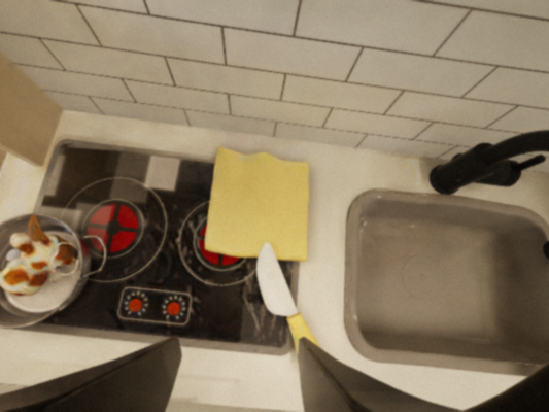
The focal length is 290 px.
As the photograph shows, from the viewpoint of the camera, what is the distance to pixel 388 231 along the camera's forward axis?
1.281ft

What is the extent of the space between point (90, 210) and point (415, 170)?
0.367 m

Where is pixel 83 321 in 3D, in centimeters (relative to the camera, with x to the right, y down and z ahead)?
(-18.1, 11.0, 26.9)

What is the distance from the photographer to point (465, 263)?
390mm

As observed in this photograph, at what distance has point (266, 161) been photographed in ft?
1.044

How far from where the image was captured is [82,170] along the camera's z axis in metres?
0.304

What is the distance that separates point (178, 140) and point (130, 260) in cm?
14.0

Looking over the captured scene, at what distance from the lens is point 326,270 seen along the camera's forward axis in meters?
0.306

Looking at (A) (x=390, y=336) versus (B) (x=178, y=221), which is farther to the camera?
(A) (x=390, y=336)

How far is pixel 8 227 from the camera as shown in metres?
0.260

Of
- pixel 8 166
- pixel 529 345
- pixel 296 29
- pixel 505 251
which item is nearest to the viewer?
pixel 296 29

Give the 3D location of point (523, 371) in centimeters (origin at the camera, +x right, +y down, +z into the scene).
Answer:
(25.1, 16.7, 29.4)

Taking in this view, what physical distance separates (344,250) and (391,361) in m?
0.115

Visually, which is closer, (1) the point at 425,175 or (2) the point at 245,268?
(2) the point at 245,268

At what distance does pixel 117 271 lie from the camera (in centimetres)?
28.3

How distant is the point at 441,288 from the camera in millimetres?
379

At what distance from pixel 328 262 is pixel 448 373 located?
0.161 m
